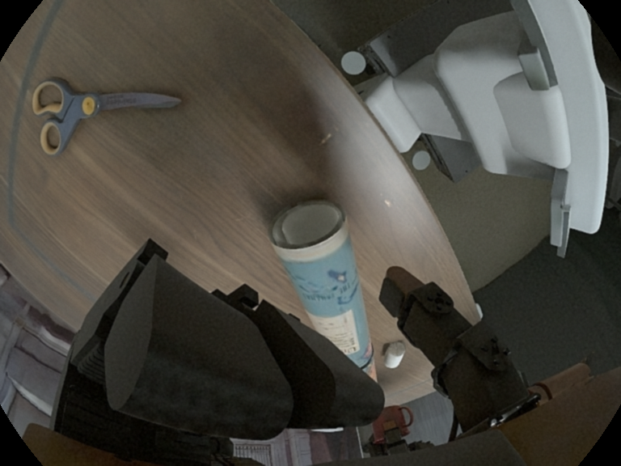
What depth would a depth sensor at the camera report for the rolled map at (327, 293) (inches)?
=> 7.7 in
What depth would a depth sensor at the camera report for the scissors at (66, 121) (inches)?
=> 5.1 in
What depth would a depth sensor at the camera report for the small white cylinder at (395, 356) (inches)?
=> 14.4 in
What depth would a depth sensor at the camera report for the surface at (273, 192) (inches)?
=> 8.3 in
